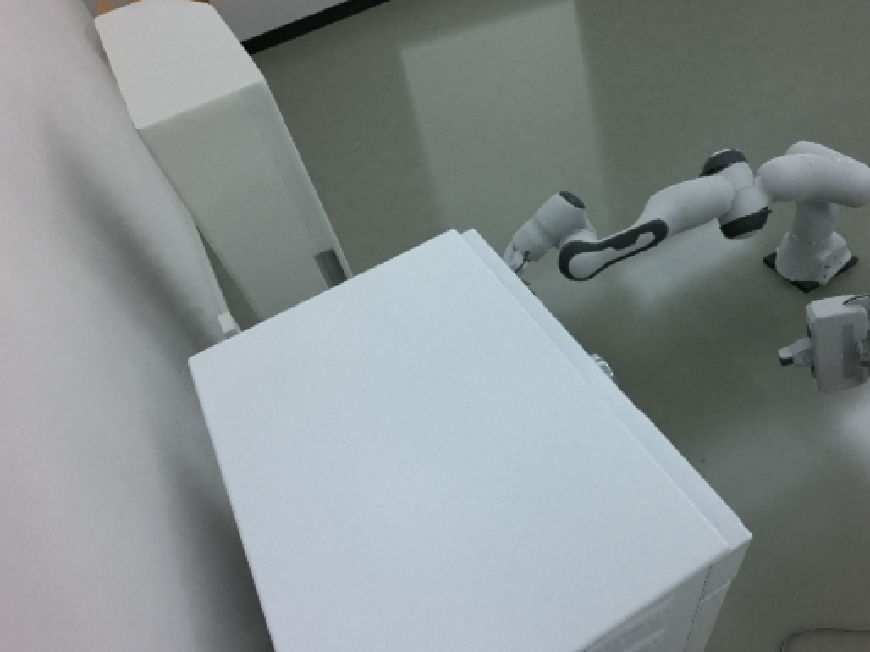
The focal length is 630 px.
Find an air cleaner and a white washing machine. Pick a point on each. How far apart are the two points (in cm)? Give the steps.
Air cleaner: at (261, 195), depth ≈ 105.4 cm
White washing machine: at (503, 566), depth ≈ 63.3 cm
Difference in the image plane ≈ 61.5 cm
Depth difference = 105.4 - 63.3 = 42.1 cm
Distance = sqrt(difference in the image plane^2 + depth difference^2) = sqrt(61.5^2 + 42.1^2) = 74.5 cm
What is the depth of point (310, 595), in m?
0.64
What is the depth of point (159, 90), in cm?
97.4
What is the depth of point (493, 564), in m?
0.64
